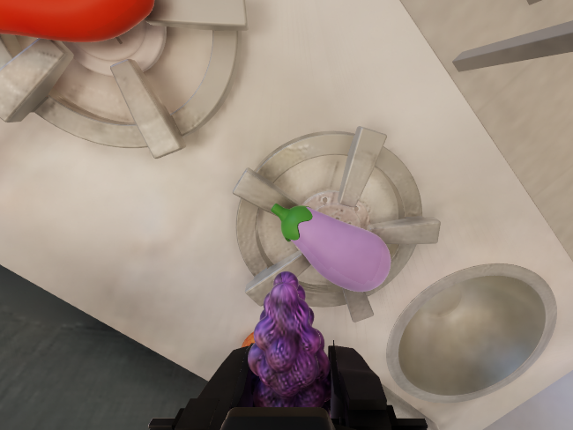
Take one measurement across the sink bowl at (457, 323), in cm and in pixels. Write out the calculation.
Real span ≈ 16.2 cm
Opposite edges: (390, 373), (553, 292)
Span in pixels = √((553 − 390)² + (373 − 292)²) = 182 px
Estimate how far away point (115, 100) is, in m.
0.164
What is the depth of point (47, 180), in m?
0.177
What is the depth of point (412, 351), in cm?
30.8
